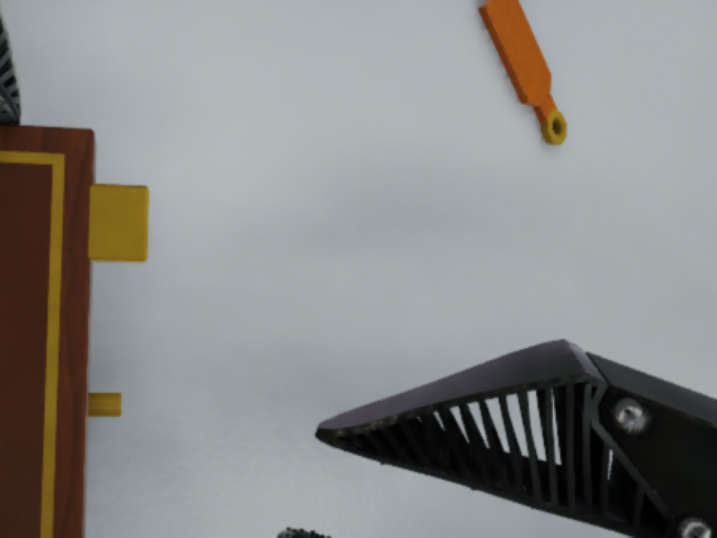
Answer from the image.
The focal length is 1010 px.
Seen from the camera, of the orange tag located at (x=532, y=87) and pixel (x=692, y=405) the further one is the orange tag located at (x=532, y=87).
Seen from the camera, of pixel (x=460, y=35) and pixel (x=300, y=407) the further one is pixel (x=460, y=35).
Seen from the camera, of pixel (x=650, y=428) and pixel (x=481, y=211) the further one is pixel (x=481, y=211).
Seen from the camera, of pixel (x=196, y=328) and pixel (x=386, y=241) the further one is pixel (x=386, y=241).
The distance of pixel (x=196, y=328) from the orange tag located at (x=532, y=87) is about 19 centimetres.
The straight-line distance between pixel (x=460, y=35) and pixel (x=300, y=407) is 16 centimetres.
